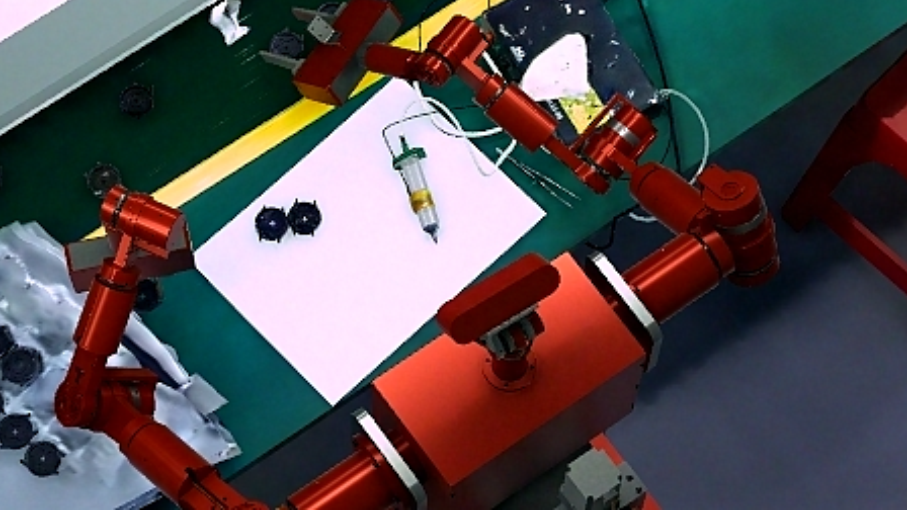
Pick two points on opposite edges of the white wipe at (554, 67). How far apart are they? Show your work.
Actual span ≈ 8.8 cm
Edges: (526, 71), (587, 63)
Apparent span = √((587 - 526)² + (71 - 63)²) = 62 px
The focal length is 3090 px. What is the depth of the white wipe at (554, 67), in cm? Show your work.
Distance = focal length · actual span / apparent span = 3090 · 8.8 / 62 = 438.6 cm
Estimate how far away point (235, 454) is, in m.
4.24
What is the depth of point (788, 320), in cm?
517.3
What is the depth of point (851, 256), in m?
5.22
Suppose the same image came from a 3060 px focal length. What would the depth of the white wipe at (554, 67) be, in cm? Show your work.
Distance = focal length · actual span / apparent span = 3060 · 8.8 / 62 = 434.3 cm
